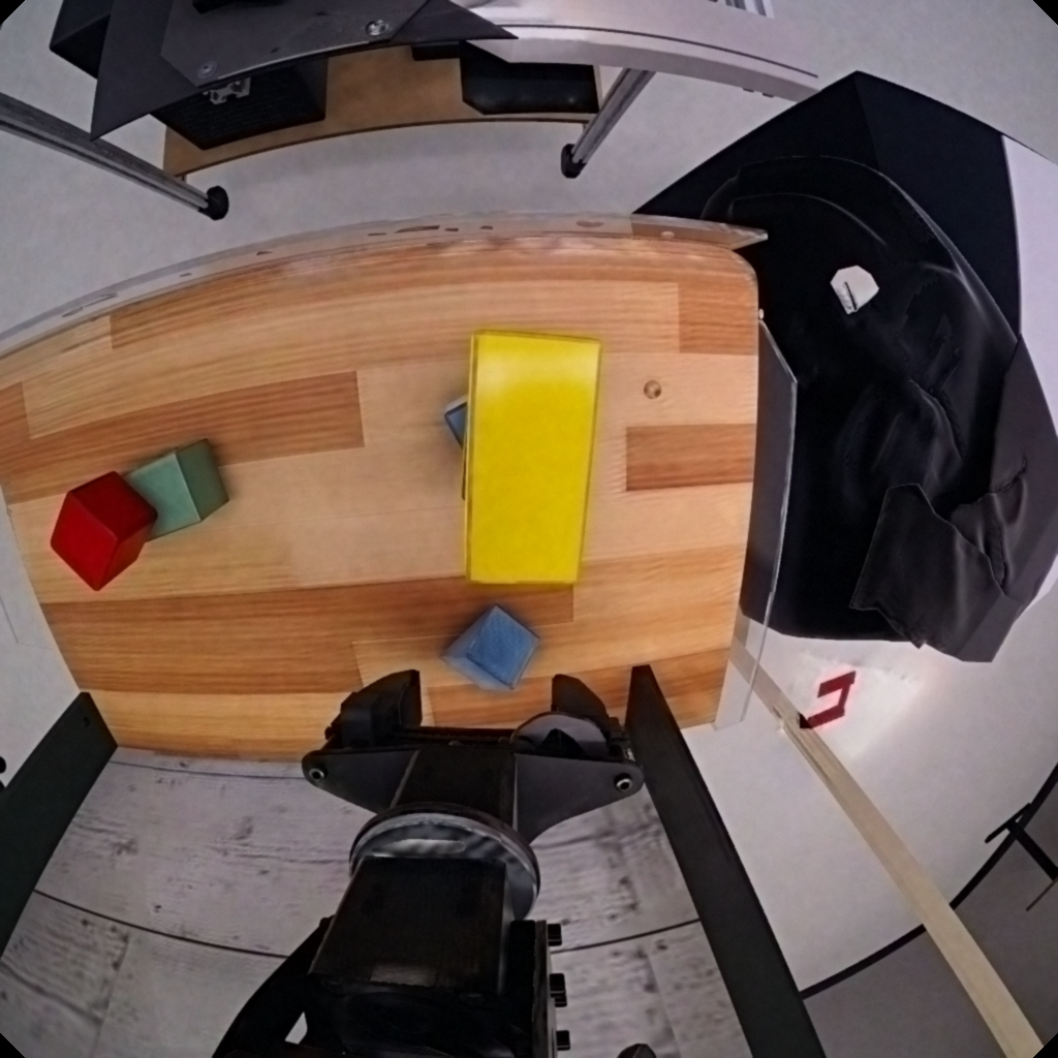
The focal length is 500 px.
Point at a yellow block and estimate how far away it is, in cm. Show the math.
Pixel: (518, 463)
Edges: (523, 583), (537, 332)
Size in pixels = √((537 - 523)² + (583 - 332)²) = 251 px
True size ≈ 5.9 cm
Depth = focal length · true size / size in pixels = 500 · 5.9 / 251 = 11.8 cm
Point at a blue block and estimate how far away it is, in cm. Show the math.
Pixel: (494, 642)
Edges: (467, 630), (522, 674)
Size in pixels = √((522 - 467)² + (674 - 630)²) = 70 px
True size ≈ 3.2 cm
Depth = focal length · true size / size in pixels = 500 · 3.2 / 70 = 22.9 cm
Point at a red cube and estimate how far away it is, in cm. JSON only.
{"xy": [96, 542], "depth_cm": 13.1}
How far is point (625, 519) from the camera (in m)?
0.22
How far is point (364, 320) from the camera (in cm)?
17.6
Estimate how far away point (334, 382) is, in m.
0.18
